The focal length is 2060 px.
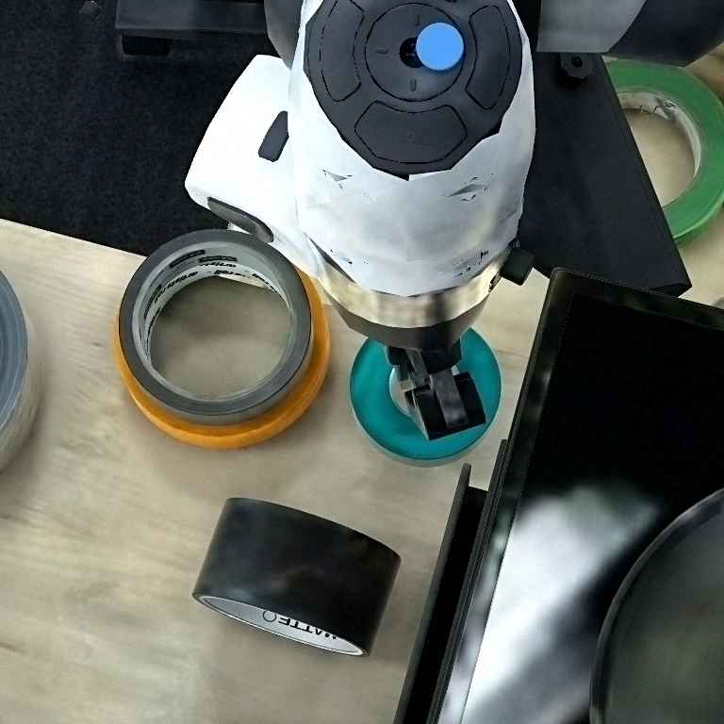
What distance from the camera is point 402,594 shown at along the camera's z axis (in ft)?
3.32

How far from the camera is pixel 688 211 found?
1196 millimetres

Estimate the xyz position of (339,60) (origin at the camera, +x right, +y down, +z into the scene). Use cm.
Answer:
(-0.7, -9.6, 65.6)

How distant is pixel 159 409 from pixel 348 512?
107 millimetres

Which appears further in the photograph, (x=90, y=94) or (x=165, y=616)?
(x=90, y=94)

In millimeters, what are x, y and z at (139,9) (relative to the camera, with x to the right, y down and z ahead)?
(-213, -336, 1965)

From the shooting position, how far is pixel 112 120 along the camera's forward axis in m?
2.03

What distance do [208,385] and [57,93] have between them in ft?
3.46

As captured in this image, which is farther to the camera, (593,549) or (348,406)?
(348,406)

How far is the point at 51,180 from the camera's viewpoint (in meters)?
2.01

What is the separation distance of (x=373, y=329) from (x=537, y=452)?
9.87 inches

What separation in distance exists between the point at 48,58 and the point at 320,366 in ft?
3.64

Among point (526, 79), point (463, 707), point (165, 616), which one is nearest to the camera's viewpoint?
point (463, 707)

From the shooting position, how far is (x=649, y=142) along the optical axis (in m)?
1.24

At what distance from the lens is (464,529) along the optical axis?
0.74 metres

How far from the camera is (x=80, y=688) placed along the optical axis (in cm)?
100.4

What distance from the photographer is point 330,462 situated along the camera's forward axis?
1031mm
